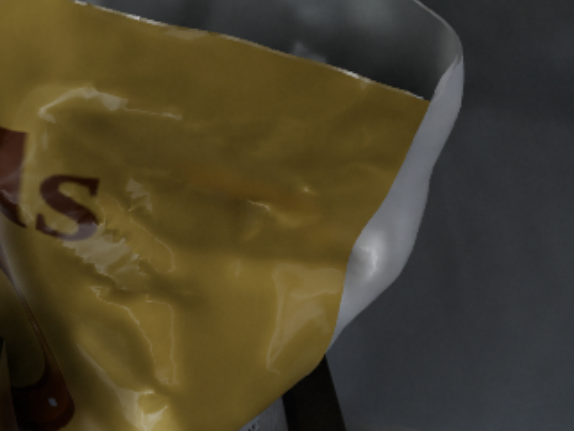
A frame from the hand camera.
[INFO] measured distance the yellow wrapper @ (x=245, y=120) to the point at (x=202, y=295): 2.3 centimeters
[INFO] nearer to lens (the yellow wrapper @ (x=245, y=120) / the point at (x=464, y=392)): the yellow wrapper @ (x=245, y=120)
[INFO] the point at (x=202, y=295) distance from viewpoint: 13.1 centimeters
[INFO] deeper object, the point at (x=208, y=131) vs the point at (x=515, y=36): the point at (x=515, y=36)
[INFO] more remote of the point at (x=503, y=186) and the point at (x=256, y=299): the point at (x=503, y=186)
[INFO] sensor-to-point at (x=403, y=68) distance: 13.4 centimeters
[INFO] Euclidean distance the point at (x=403, y=68) to the point at (x=503, y=186): 37.9 centimeters
[INFO] the point at (x=208, y=131) to the point at (x=256, y=299) dist: 2.3 centimeters
